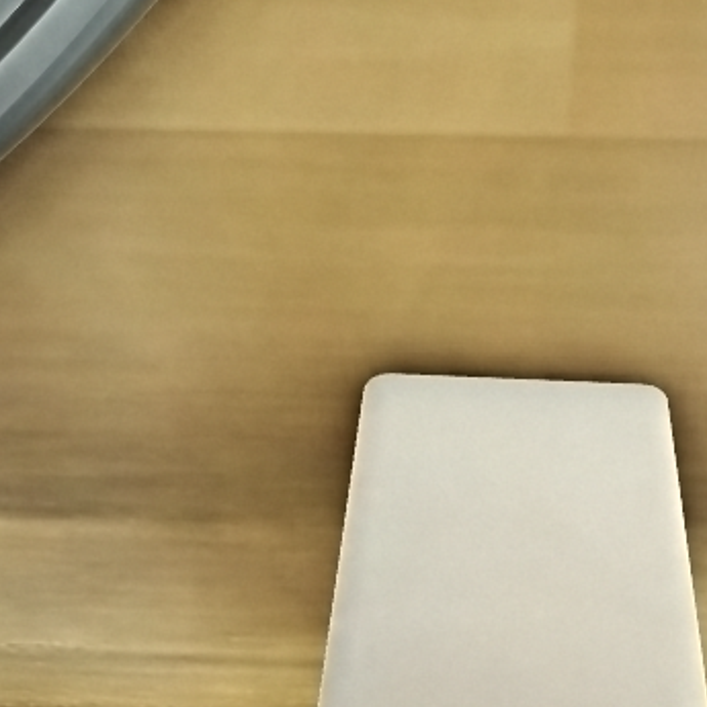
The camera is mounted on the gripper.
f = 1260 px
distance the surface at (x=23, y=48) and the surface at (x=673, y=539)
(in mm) 71
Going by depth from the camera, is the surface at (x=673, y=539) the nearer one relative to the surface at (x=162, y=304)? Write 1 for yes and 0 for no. 1
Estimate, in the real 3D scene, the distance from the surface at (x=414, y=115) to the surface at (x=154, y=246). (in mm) 31
